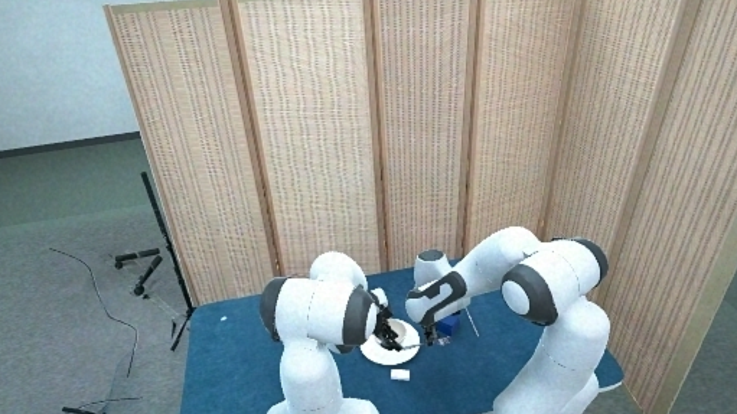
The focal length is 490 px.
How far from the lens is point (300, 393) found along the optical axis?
85.7cm

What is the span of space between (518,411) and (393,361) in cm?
64.7

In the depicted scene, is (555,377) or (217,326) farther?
(217,326)

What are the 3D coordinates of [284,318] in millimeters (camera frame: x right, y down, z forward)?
(-149, 198, 867)

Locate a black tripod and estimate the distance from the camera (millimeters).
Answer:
(153, 199), 2224 millimeters

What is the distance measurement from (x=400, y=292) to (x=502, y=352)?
450 mm

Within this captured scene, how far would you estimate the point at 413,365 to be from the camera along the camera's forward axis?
1.628m

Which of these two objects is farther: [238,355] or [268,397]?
[238,355]

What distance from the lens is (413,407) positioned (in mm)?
1494

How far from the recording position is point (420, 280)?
1.351 m

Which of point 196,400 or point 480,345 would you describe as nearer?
point 196,400

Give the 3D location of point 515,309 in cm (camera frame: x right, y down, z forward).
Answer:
(27.1, 19.0, 92.1)

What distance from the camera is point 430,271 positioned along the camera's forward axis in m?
1.322

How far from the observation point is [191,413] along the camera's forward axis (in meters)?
1.500

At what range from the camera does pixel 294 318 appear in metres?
0.861

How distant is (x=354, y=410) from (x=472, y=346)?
0.758 meters

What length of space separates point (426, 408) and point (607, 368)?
1.971ft

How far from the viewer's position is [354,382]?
5.174 ft
